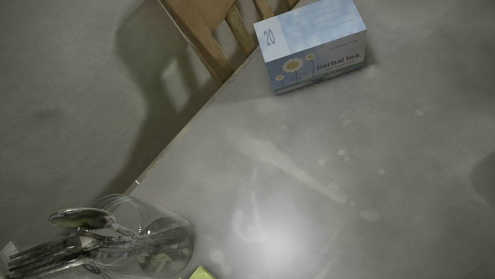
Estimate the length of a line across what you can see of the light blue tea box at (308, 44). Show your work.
Actual size ≈ 12.8 cm
Opposite edges: (263, 59), (365, 26)
Size in pixels = √((365 - 263)² + (59 - 26)²) = 107 px
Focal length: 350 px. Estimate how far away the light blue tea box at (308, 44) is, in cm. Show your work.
Distance = focal length × actual size / size in pixels = 350 × 12.8 / 107 = 41.9 cm
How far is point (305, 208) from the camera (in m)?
0.427
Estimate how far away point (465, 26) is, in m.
0.479
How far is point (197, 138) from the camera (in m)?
0.504
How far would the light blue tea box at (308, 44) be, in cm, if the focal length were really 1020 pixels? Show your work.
Distance = focal length × actual size / size in pixels = 1020 × 12.8 / 107 = 122.0 cm
